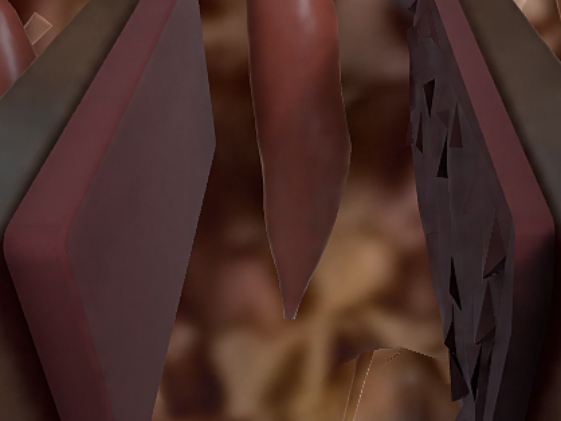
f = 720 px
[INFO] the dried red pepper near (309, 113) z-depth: 7 cm
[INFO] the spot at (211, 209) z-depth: 9 cm
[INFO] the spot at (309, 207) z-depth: 8 cm
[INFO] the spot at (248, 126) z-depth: 9 cm
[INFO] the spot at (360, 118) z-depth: 8 cm
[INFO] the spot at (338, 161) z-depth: 8 cm
